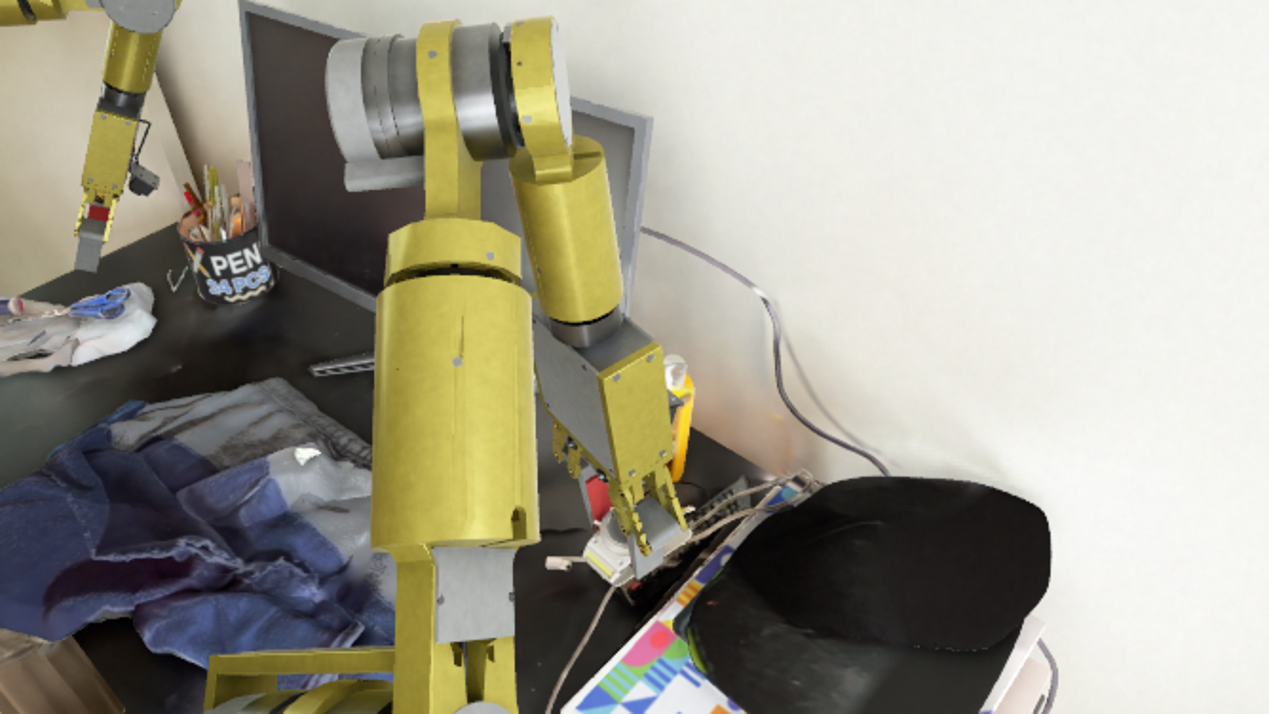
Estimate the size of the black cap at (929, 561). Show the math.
Actual size ≈ 22.3 cm
Opposite edges: (741, 541), (1050, 575)
Size in pixels = √((1050 − 741)² + (575 − 541)²) = 311 px
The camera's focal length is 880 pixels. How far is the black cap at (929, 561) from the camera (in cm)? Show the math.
Depth = focal length × actual size / size in pixels = 880 × 22.3 / 311 = 63.1 cm
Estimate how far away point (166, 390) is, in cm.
100.0
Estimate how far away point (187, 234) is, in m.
1.110
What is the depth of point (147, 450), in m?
0.897
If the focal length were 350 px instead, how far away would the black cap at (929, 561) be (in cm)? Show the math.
Depth = focal length × actual size / size in pixels = 350 × 22.3 / 311 = 25.1 cm
